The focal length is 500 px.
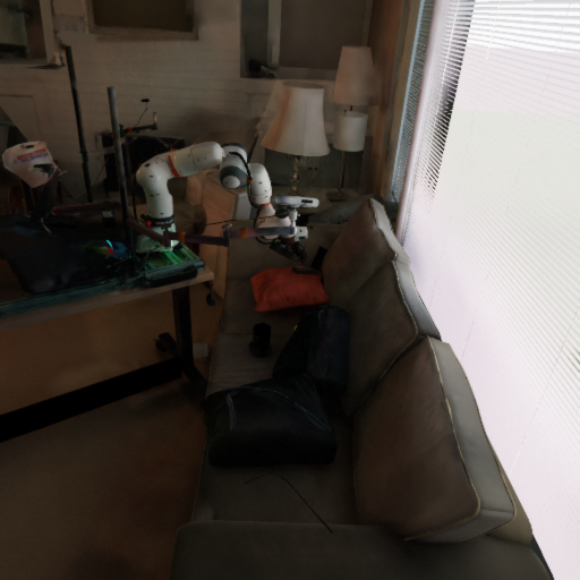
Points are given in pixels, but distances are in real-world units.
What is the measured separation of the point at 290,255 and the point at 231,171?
1.702ft

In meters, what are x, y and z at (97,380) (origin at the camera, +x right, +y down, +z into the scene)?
(-1.019, 0.478, 2.653)

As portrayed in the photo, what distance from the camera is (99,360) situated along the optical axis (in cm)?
278.9

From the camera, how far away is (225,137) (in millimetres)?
3862

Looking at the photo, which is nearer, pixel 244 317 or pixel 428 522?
pixel 428 522

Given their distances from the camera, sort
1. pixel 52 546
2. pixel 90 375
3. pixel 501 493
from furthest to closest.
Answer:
pixel 90 375
pixel 52 546
pixel 501 493

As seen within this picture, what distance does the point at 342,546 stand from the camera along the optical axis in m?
1.211

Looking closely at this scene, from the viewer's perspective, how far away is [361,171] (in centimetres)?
413.5

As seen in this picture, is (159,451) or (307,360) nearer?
(307,360)

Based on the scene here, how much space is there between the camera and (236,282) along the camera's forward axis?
2804mm

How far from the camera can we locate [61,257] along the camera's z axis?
188.8 centimetres

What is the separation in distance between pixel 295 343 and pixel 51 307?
95.2 cm

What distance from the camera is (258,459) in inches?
65.14

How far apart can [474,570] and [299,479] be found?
63.3cm

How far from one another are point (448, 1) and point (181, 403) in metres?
2.352

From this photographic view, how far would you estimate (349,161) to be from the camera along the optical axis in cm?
410.3

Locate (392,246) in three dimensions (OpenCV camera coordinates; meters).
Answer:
(0.466, -0.198, 2.274)
